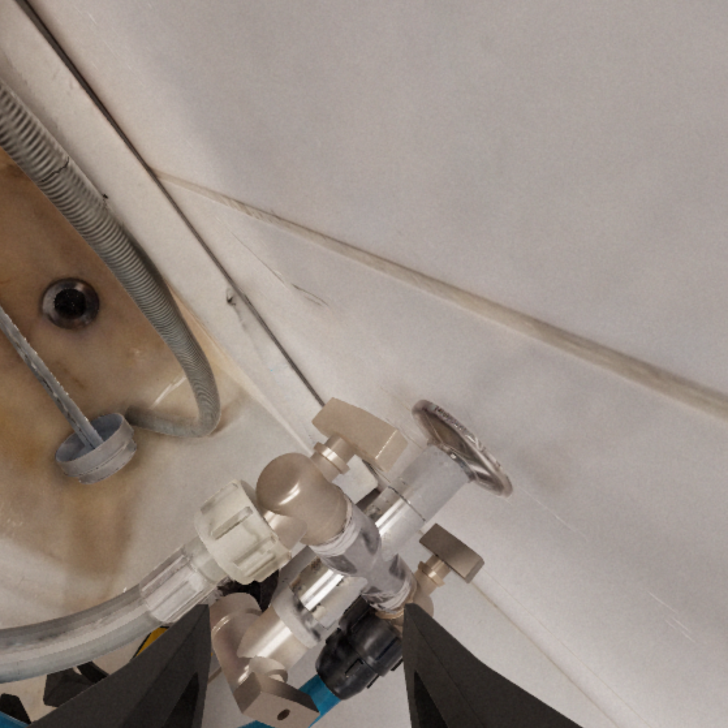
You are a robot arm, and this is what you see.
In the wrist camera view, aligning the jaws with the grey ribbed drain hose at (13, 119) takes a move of 6.4 inches left and 5.6 inches up.
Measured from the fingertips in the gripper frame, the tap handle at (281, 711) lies 0.4 inches left, 3.2 inches down and 2.0 inches forward.
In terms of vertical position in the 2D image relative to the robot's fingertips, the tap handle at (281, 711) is further down.
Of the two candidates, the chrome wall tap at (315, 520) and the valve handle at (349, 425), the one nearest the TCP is the chrome wall tap.
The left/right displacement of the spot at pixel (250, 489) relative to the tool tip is 0.8 inches left.
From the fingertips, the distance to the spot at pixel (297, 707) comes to 3.7 inches.
